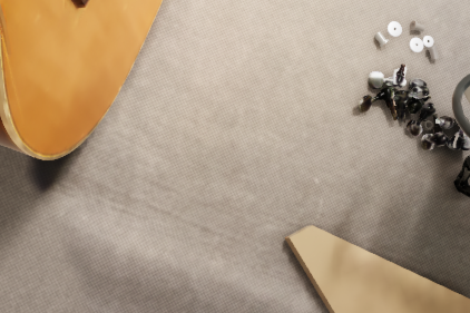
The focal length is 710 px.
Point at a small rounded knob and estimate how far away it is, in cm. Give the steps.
Pixel: (375, 82)
Endpoints: (368, 84), (404, 75)
Size in pixels = √((404 - 368)² + (84 - 75)²) = 37 px
Physical size ≈ 4.1 cm
Distance from the camera = focal length · physical size / size in pixels = 710 · 4.1 / 37 = 78.7 cm
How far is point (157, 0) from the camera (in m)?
0.73
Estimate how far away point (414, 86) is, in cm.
82.3
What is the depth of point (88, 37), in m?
0.58
